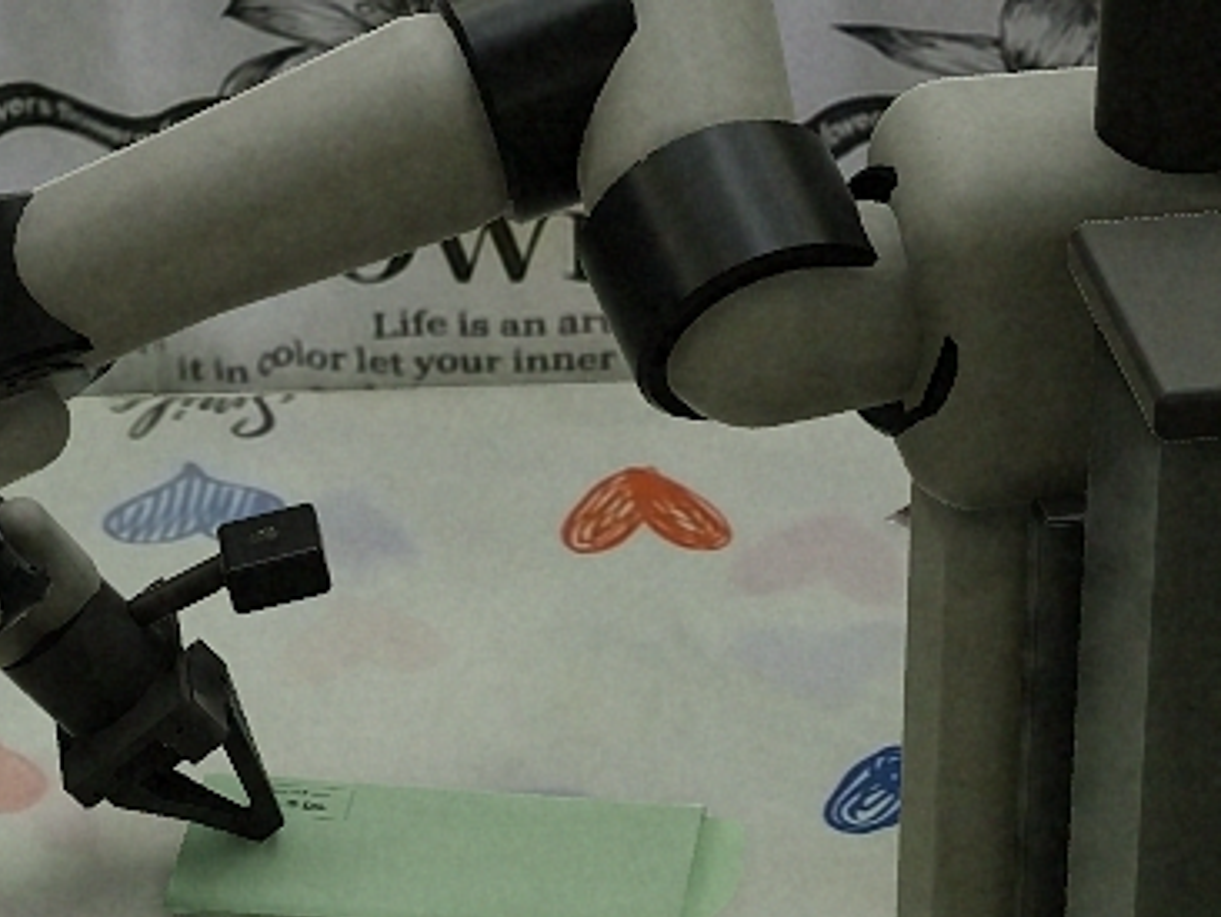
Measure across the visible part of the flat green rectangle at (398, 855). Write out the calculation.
Real size ≈ 23.3 cm
Opposite edges: (183, 839), (736, 882)
Size in the image = √((736 − 183)² + (882 − 839)²) = 555 px
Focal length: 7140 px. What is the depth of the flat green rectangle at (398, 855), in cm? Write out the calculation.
Depth = focal length × real size / size in the image = 7140 × 23.3 / 555 = 299.8 cm
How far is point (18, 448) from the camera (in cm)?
254.7
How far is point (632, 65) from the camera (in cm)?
249.8
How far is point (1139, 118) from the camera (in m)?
2.45
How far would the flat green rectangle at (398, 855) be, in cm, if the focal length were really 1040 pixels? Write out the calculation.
Depth = focal length × real size / size in the image = 1040 × 23.3 / 555 = 43.7 cm
